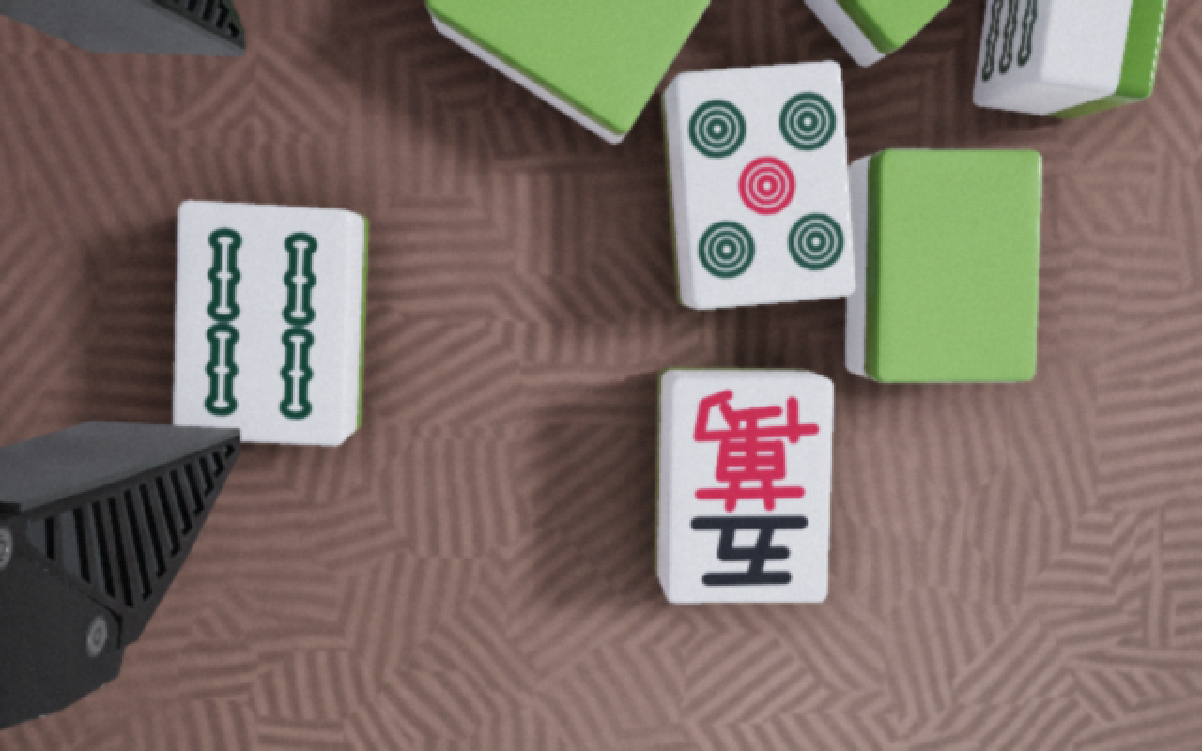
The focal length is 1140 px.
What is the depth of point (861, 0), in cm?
23.7
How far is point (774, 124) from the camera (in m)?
0.239
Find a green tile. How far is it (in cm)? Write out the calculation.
Position in the image: (906, 323)
Edges: (940, 382), (946, 150)
Size in pixels = √((946 - 940)² + (382 - 150)²) = 232 px
True size ≈ 4.9 cm
Depth = focal length · true size / size in pixels = 1140 · 4.9 / 232 = 24.1 cm
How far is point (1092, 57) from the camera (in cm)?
23.1
